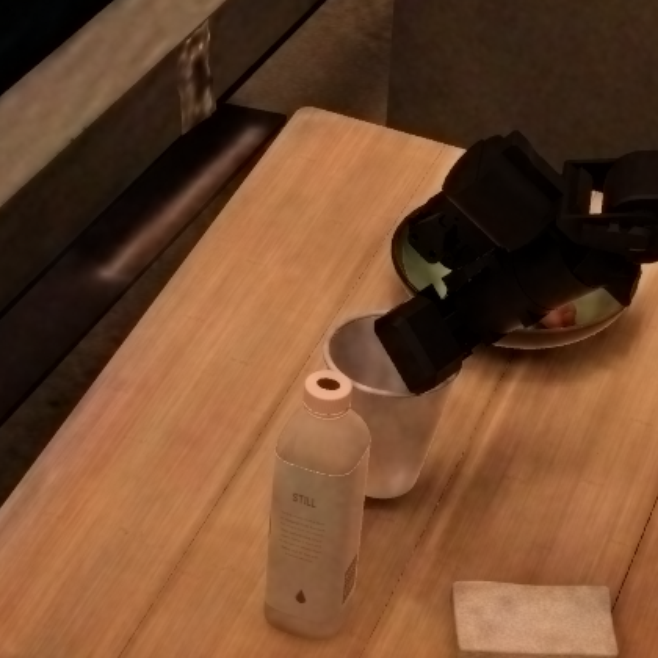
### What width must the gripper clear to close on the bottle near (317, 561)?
0.07 m.

